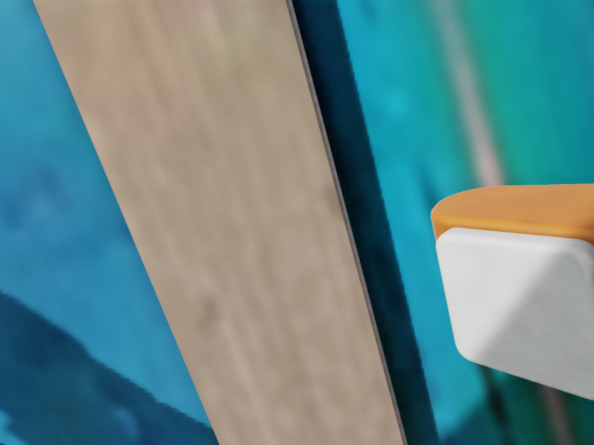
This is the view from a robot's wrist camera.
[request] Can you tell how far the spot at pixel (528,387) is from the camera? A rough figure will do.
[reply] Approximately 15 centimetres
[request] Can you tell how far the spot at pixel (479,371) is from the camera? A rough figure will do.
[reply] Approximately 15 centimetres
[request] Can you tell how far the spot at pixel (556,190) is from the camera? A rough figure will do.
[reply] Approximately 9 centimetres
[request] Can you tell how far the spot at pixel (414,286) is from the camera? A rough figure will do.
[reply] Approximately 14 centimetres
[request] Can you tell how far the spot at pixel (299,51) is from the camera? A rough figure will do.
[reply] Approximately 10 centimetres
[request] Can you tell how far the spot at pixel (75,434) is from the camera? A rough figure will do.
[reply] Approximately 16 centimetres
